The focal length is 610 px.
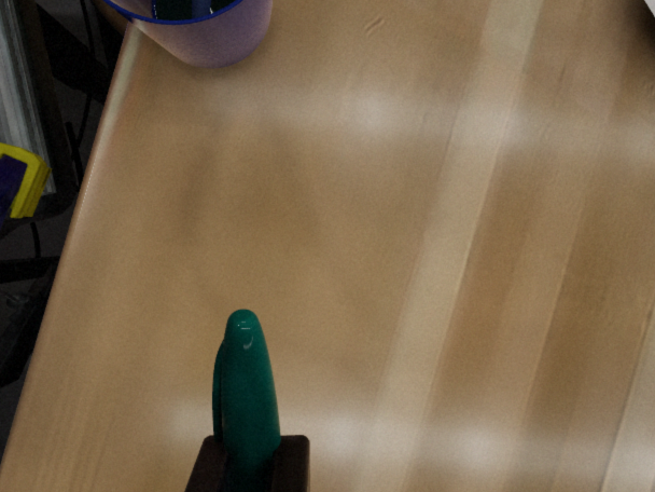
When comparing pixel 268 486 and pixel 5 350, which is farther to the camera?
pixel 5 350

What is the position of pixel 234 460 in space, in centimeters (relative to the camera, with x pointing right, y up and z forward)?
(-1.9, -4.4, 12.5)

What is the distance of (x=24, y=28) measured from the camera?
356 millimetres

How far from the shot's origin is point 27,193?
31.5cm

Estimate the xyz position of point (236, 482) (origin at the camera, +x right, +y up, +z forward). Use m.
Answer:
(-0.019, -0.050, 0.128)

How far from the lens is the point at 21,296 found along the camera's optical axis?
1.312 ft

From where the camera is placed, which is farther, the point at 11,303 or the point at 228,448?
the point at 11,303

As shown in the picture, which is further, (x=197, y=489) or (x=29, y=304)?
(x=29, y=304)

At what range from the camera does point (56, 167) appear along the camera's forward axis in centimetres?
35.8

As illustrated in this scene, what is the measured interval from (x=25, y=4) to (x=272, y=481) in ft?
1.164

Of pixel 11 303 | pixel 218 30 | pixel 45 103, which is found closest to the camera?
pixel 218 30

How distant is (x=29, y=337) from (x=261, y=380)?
364 millimetres

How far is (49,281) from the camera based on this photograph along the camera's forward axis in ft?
1.385

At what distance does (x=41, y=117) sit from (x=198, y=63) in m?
0.117

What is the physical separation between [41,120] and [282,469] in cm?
30.7

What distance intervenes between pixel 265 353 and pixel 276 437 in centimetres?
2.1

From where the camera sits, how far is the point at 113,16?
62.7 centimetres

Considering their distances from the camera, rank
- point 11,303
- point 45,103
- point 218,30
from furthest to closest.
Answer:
point 11,303 > point 45,103 > point 218,30

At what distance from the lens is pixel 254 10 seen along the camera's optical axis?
249mm

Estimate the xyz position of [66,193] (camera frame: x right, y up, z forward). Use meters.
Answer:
(-0.159, 0.032, 0.371)

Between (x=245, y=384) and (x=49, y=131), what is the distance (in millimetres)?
300

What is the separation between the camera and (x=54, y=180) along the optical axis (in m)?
0.356

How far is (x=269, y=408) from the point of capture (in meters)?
0.121
